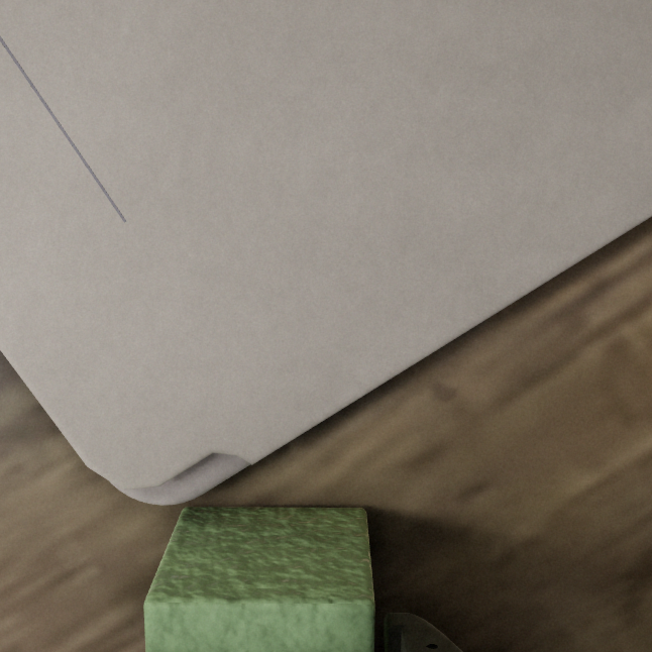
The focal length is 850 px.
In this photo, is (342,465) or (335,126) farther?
(342,465)

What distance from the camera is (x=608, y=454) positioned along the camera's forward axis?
154 millimetres

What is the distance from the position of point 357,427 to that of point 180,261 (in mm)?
45

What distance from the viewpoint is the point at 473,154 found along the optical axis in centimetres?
13.0

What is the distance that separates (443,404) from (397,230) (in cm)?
3.6

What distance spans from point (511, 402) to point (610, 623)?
48mm

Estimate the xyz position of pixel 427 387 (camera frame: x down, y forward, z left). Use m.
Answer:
(0.011, 0.151, -0.018)

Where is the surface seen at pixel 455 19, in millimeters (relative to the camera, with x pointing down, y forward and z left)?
(-46, 126, -19)

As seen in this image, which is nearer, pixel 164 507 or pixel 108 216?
pixel 108 216

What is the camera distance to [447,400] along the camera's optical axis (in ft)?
0.498

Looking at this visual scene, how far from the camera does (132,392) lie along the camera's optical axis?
5.47 inches

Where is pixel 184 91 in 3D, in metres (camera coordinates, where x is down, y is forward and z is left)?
(-0.036, 0.129, 0.022)

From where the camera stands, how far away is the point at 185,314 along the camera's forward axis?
0.136 metres

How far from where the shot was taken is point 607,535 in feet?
0.515

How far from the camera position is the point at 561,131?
12.9 centimetres

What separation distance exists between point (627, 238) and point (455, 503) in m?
0.056

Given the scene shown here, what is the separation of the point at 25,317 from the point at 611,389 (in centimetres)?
10.1

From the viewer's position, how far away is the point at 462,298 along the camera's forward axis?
0.135 meters

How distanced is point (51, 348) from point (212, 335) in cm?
2.6

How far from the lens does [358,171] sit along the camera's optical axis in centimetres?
13.1

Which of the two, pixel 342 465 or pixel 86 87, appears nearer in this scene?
pixel 86 87
